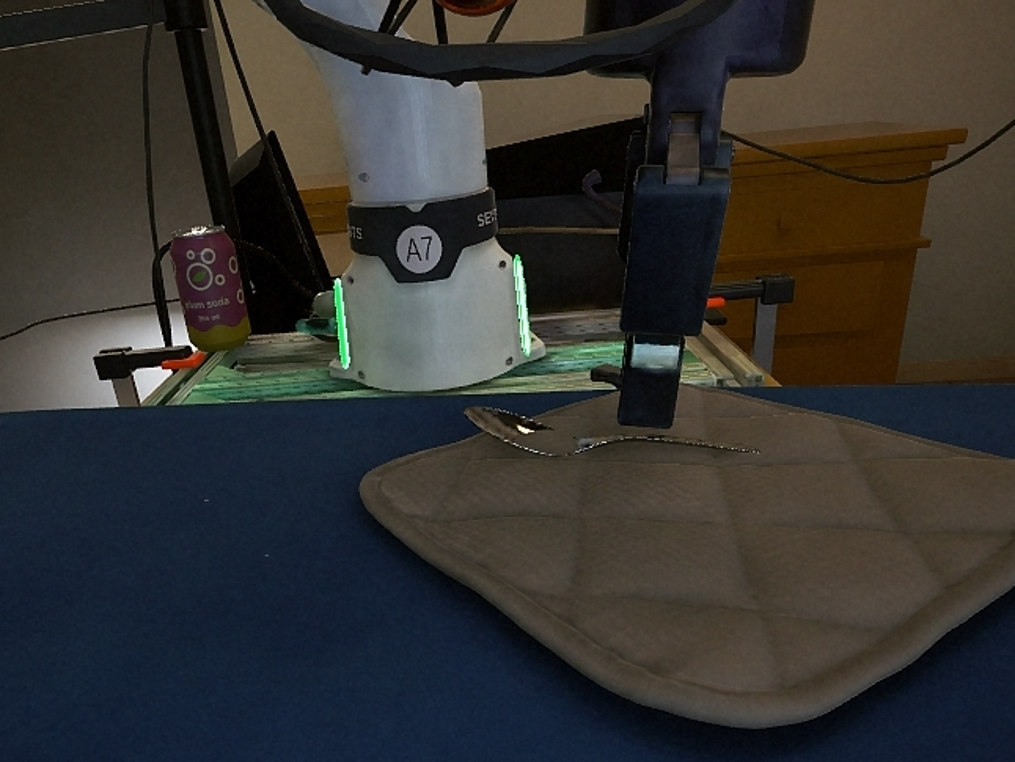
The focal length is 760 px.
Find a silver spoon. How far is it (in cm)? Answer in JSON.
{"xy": [517, 424], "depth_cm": 35.7}
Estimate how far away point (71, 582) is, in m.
0.283
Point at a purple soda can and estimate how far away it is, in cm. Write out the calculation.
Position in the image: (208, 278)
Opposite edges: (197, 228), (221, 350)
Apparent size = sqrt((221 - 197)**2 + (350 - 228)**2) = 124 px
Real size ~ 12.2 cm
Distance from the camera = focal length * real size / apparent size = 760 * 12.2 / 124 = 74.8 cm
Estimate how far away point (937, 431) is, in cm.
36.1
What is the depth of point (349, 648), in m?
0.234
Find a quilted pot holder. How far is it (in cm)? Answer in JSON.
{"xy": [739, 575], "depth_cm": 23.8}
